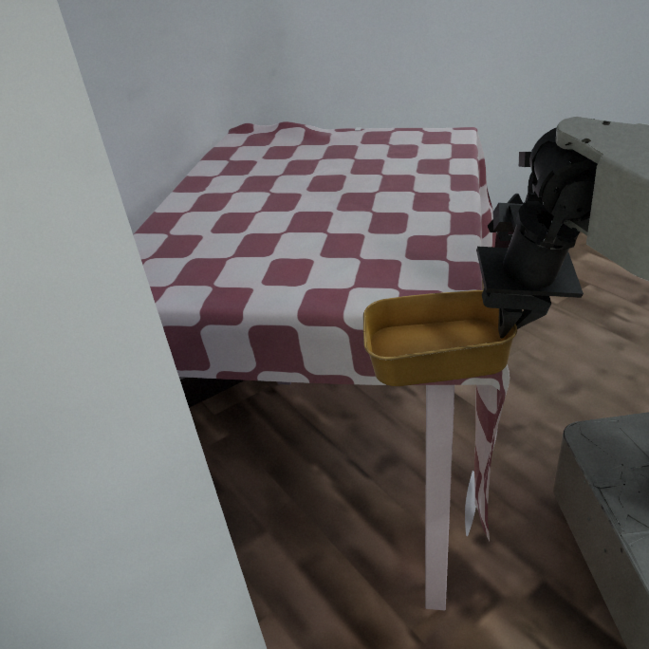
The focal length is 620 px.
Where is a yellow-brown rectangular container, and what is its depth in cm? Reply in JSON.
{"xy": [403, 329], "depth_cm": 77.1}
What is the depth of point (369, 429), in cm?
180.3
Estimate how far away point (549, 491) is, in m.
1.582
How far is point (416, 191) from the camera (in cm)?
119.4
